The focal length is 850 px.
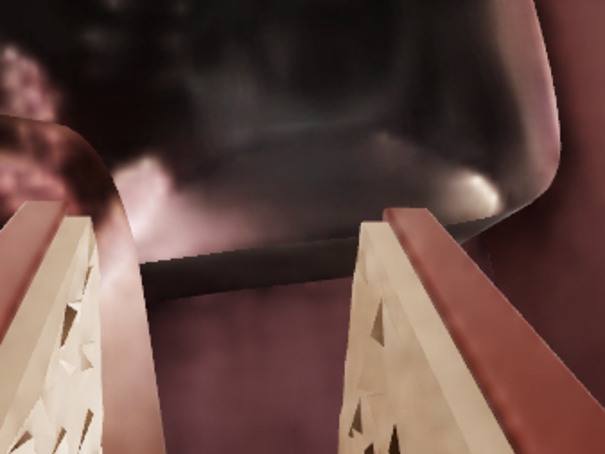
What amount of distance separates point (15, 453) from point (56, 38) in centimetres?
7.6

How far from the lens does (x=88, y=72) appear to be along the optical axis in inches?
4.11

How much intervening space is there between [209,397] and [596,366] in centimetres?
5.9

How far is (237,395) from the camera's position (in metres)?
0.138

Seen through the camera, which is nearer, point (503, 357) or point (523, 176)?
point (503, 357)

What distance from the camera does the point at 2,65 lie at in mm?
103

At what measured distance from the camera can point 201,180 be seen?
106 millimetres

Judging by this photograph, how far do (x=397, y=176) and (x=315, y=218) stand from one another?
1.2cm

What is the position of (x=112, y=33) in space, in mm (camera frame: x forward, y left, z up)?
(106, 24, 24)

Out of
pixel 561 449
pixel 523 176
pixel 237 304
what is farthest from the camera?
pixel 237 304

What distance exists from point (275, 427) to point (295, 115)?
55 millimetres

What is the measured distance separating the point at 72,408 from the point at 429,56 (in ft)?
0.252

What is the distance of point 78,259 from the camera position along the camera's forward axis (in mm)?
59

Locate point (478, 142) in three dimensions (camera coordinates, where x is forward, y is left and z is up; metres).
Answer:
(0.116, -0.023, 0.011)

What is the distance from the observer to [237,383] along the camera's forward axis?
139 millimetres

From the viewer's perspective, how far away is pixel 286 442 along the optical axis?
0.453ft

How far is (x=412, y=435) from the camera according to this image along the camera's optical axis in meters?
0.048

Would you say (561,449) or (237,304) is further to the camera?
(237,304)

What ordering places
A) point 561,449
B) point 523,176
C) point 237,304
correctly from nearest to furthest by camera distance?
point 561,449
point 523,176
point 237,304

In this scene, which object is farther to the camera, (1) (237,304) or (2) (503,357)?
(1) (237,304)

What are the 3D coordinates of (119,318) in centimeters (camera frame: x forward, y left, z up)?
(9.7, 2.1, -1.1)

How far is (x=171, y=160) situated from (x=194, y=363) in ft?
0.148

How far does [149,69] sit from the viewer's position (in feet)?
0.348
